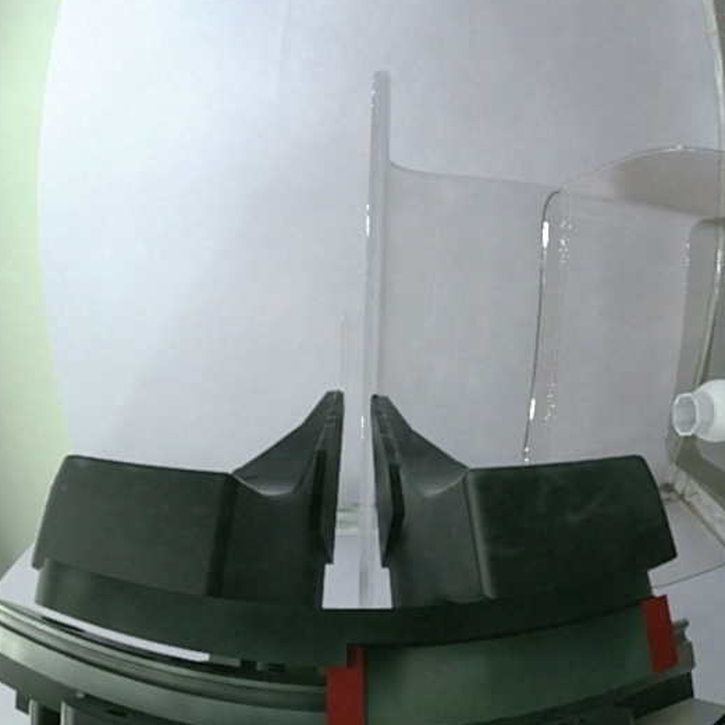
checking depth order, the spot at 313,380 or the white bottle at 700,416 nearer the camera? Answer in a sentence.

Between the white bottle at 700,416 and the spot at 313,380, the nearer to the camera turns out to be the white bottle at 700,416.

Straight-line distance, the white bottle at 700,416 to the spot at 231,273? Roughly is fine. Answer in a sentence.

A string stretched from the white bottle at 700,416 to the spot at 231,273 would measure 47 cm.

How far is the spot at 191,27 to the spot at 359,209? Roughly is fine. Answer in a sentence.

The estimated distance from the spot at 359,209 to the spot at 191,27 is 32 cm.

